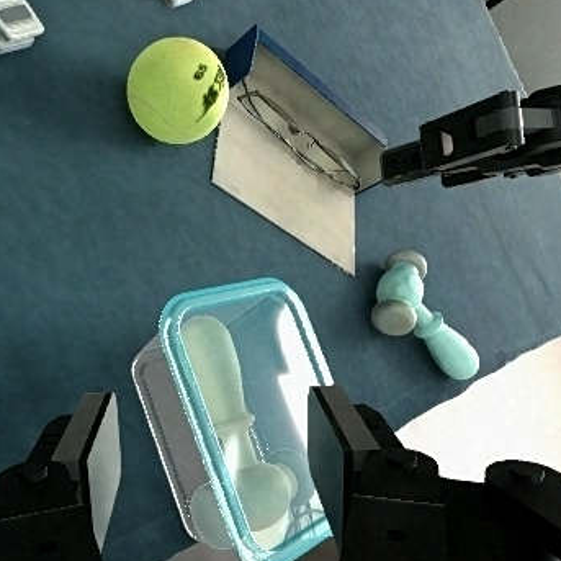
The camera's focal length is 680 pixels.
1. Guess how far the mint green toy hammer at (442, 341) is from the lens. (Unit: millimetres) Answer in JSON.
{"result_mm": 597}
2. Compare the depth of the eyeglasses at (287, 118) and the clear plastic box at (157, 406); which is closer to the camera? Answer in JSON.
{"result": "clear plastic box"}
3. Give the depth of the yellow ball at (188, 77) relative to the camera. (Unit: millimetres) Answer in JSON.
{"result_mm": 417}
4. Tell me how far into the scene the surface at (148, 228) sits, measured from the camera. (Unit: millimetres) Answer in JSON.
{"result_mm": 425}
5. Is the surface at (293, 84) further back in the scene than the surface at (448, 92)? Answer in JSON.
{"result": false}
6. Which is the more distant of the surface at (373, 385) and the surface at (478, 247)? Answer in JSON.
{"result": "surface at (478, 247)"}
